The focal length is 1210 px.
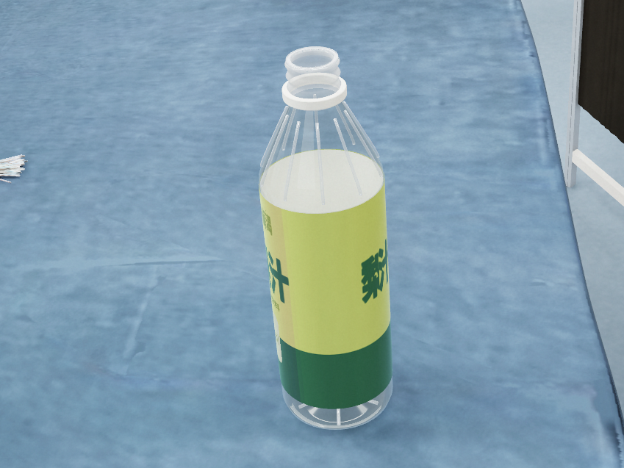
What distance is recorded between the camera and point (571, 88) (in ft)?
7.124

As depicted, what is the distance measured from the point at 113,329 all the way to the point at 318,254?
0.213 meters

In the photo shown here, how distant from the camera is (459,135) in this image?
936 millimetres

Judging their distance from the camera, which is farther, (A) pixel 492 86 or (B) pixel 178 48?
(B) pixel 178 48

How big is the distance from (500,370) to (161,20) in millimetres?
605

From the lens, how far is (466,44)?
1.073m

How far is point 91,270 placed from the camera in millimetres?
816

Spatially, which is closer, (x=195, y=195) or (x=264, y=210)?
(x=264, y=210)

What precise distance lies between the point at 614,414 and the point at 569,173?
1644mm

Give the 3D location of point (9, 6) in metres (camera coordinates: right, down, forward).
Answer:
(-0.307, -0.230, 1.225)

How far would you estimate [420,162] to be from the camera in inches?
35.69

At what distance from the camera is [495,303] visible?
29.67 inches

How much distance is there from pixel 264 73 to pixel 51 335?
378 millimetres

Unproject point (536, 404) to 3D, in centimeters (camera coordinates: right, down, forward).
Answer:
(12.5, 9.5, 67.4)

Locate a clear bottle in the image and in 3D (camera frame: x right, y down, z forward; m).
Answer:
[323,306], at (0.006, 0.037, 0.613)

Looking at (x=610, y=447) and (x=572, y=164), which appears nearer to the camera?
(x=610, y=447)

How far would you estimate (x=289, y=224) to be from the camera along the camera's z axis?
1.938 ft

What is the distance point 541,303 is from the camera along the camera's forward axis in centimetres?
75.0
